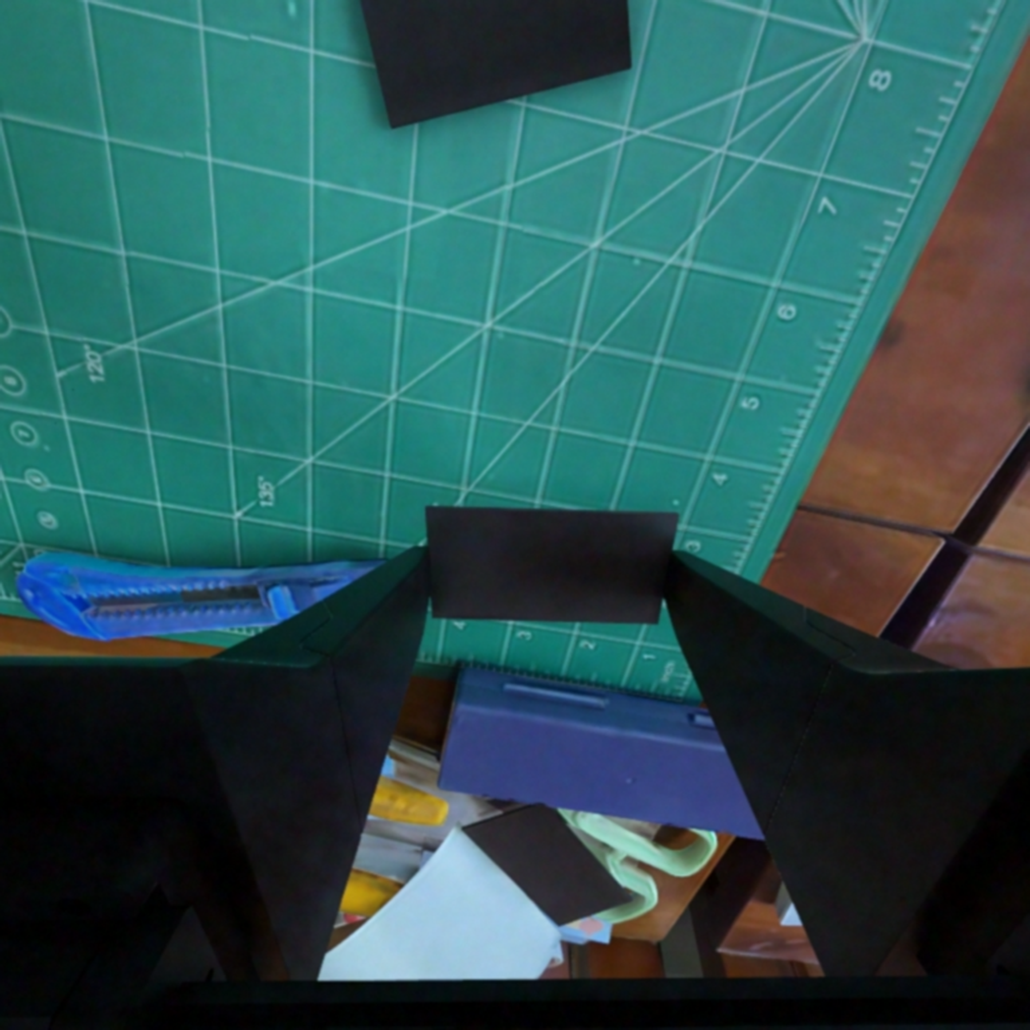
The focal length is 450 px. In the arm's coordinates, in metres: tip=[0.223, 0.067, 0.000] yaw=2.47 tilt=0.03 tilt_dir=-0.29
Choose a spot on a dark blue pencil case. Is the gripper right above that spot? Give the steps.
Dark blue pencil case: at (529, 751)
Spot straight below the gripper: (535, 501)
Error right in the picture ≈ 0.001 m
Error up in the picture ≈ -0.095 m
Picture right, in the arm's axes = (cos(yaw), sin(yaw)) = (cos(2.47), sin(2.47)) = (-0.783, 0.622)
Picture up, in the arm's axes = (-sin(yaw), cos(yaw)) = (-0.622, -0.783)
Move = error right * picture right + error up * picture up = 0.001 * (-0.783, 0.622) + (-0.095) * (-0.622, -0.783) = (0.058, 0.075) m
New position = tip + move = (0.223, 0.067) + (0.058, 0.075) = (0.281, 0.142) m
Distance to move = sqrt(0.058^2 + 0.075^2) = 0.095 m
Lined up (within 0.02 m)? 0.095 >= 0.02, so no
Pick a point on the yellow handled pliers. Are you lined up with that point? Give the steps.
Yellow handled pliers: at (392, 794)
Spot straight below the gripper: (535, 501)
Error right in the picture ≈ -0.057 m
Error up in the picture ≈ -0.136 m
Picture right, in the arm's axes = (cos(yaw), sin(yaw)) = (cos(2.47), sin(2.47)) = (-0.783, 0.622)
Picture up, in the arm's axes = (-sin(yaw), cos(yaw)) = (-0.622, -0.783)
Move = error right * picture right + error up * picture up = -0.057 * (-0.783, 0.622) + (-0.136) * (-0.622, -0.783) = (0.129, 0.071) m
New position = tip + move = (0.223, 0.067) + (0.129, 0.071) = (0.352, 0.138) m
Distance to move = sqrt(0.129^2 + 0.071^2) = 0.147 m
Lined up (within 0.02 m)? 0.147 >= 0.02, so no
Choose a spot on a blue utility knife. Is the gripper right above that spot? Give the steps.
Blue utility knife: at (95, 600)
Spot straight below the gripper: (535, 501)
Error right in the picture ≈ -0.158 m
Error up in the picture ≈ -0.042 m
Picture right, in the arm's axes = (cos(yaw), sin(yaw)) = (cos(2.47), sin(2.47)) = (-0.783, 0.622)
Picture up, in the arm's axes = (-sin(yaw), cos(yaw)) = (-0.622, -0.783)
Move = error right * picture right + error up * picture up = -0.158 * (-0.783, 0.622) + (-0.042) * (-0.622, -0.783) = (0.150, -0.065) m
New position = tip + move = (0.223, 0.067) + (0.150, -0.065) = (0.373, 0.002) m
Distance to move = sqrt(0.150^2 + (-0.065)^2) = 0.163 m
Lined up (within 0.02 m)? 0.163 >= 0.02, so no
